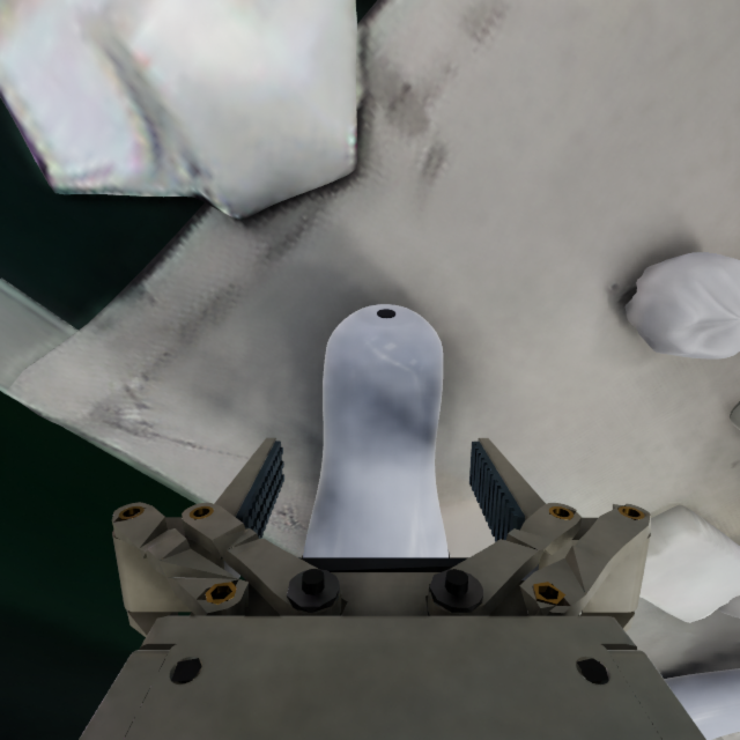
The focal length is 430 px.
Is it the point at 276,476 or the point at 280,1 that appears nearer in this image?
the point at 280,1

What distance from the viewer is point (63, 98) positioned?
0.426 ft

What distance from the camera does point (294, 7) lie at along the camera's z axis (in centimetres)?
12.0

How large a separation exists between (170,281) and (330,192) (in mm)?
70

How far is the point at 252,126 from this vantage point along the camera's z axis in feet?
0.442

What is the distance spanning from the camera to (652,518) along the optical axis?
0.257 m

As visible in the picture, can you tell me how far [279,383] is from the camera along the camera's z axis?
19.2cm

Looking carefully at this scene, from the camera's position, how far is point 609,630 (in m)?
0.072

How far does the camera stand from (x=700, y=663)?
14.23 inches

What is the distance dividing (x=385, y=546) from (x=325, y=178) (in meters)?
0.146

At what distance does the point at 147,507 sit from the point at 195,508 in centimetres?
1.3

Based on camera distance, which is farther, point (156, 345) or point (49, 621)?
point (49, 621)

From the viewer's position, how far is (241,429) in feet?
0.672

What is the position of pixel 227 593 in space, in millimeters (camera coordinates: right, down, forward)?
(-29, 45, 88)

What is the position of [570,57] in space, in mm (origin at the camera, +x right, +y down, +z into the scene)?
(63, -98, 135)

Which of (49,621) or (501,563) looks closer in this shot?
(501,563)

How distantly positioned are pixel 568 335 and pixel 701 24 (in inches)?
4.26

